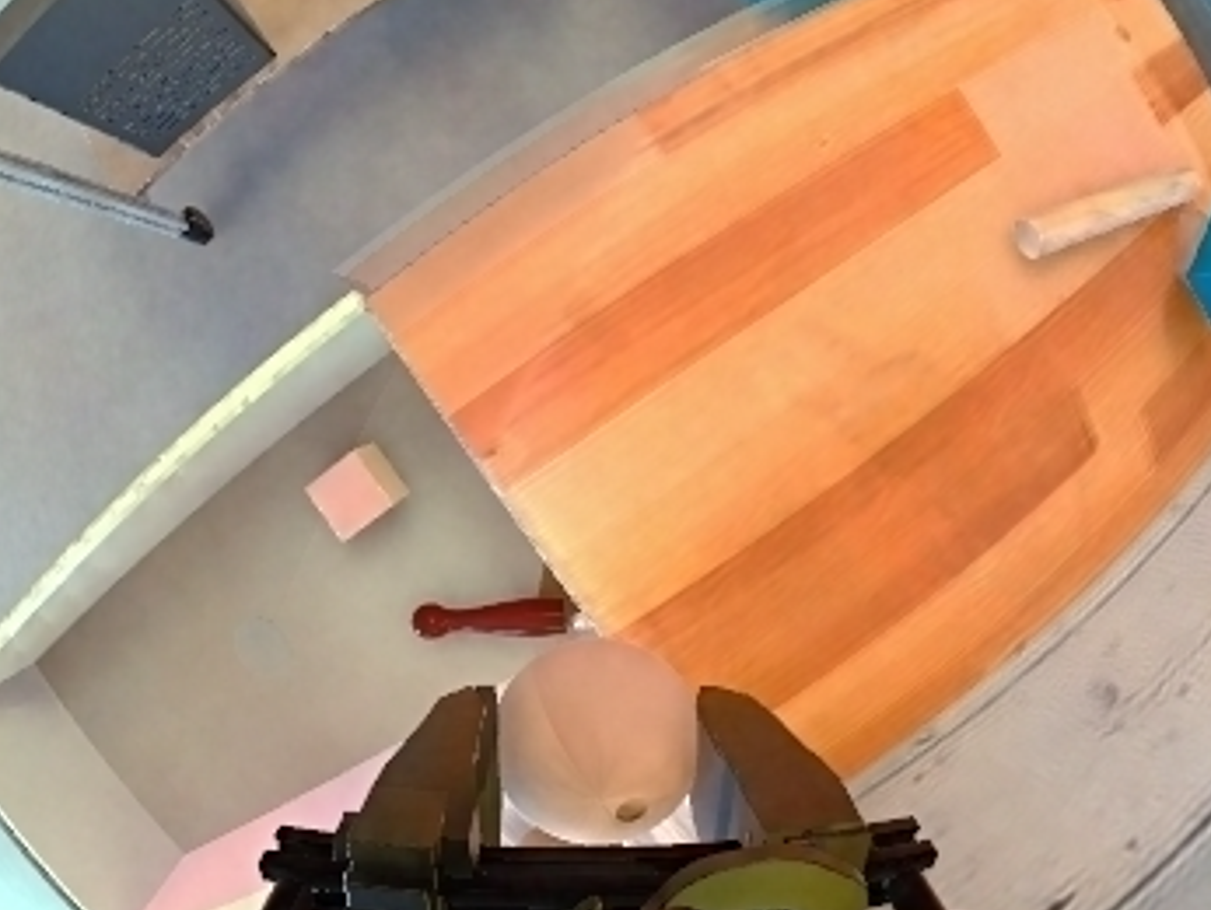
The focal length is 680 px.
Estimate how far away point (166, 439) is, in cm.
75.1
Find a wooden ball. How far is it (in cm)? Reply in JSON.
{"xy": [617, 705], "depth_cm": 10.9}
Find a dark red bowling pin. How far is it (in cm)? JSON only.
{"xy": [495, 617], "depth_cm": 29.9}
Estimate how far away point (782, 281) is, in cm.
20.6
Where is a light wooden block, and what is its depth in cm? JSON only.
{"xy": [358, 481], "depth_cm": 27.5}
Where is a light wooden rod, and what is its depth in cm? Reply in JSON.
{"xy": [1181, 187], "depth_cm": 18.3}
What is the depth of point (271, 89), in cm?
69.2
